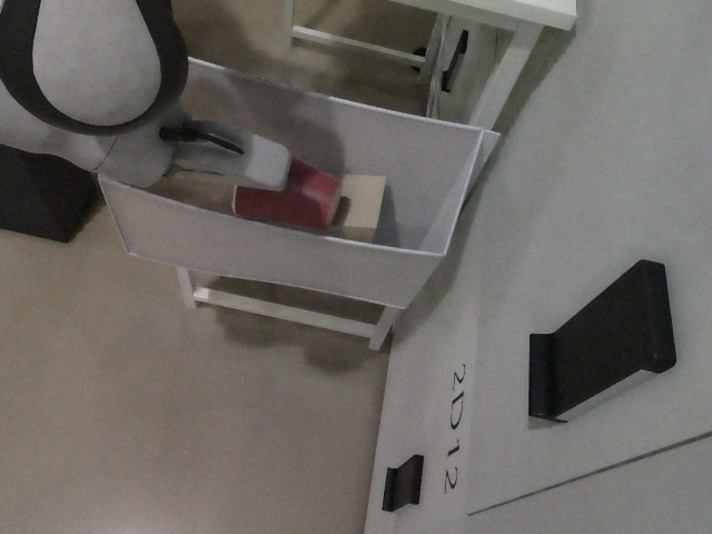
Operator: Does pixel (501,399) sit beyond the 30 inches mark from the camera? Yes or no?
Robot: no
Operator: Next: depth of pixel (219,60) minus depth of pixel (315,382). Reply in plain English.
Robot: Along the optical axis, pixel (219,60) is offset behind pixel (315,382) by 14.5 inches.
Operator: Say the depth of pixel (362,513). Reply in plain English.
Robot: Pixel (362,513) sits 37.4 inches from the camera.
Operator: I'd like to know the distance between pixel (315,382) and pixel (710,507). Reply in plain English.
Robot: The distance of pixel (315,382) from pixel (710,507) is about 34.5 inches.
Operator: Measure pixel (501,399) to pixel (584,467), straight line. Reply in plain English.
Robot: Measured in 3D, the distance from pixel (501,399) to pixel (584,467) is 5.6 inches.
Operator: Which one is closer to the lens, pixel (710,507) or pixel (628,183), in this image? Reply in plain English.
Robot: Depth-wise, of pixel (710,507) and pixel (628,183), the nearer is pixel (710,507).
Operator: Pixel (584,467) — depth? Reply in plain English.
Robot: The camera sees pixel (584,467) at a depth of 11.6 inches.
